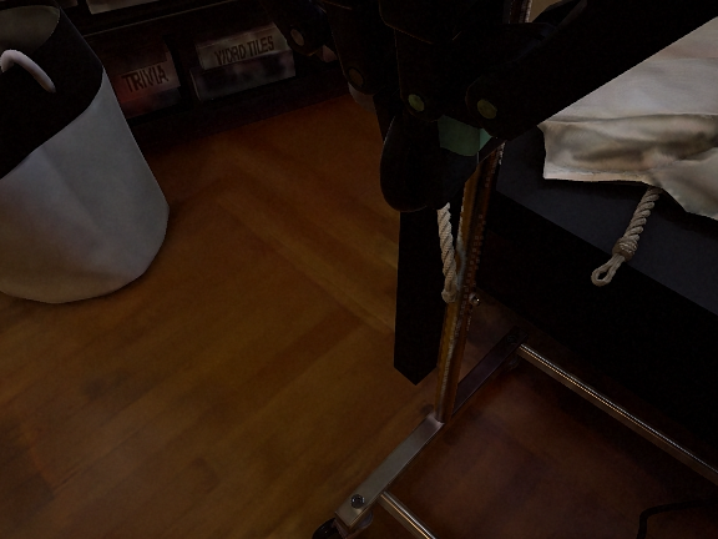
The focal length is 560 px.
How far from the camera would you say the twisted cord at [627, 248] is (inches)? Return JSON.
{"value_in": 17.3}
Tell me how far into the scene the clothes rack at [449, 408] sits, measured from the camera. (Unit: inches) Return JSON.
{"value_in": 27.1}
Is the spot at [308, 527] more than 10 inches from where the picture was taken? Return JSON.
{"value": true}
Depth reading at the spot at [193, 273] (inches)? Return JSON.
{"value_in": 41.9}
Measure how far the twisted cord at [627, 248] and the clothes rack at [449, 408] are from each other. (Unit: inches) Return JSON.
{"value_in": 12.9}
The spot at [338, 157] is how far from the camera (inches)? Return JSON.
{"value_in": 50.3}
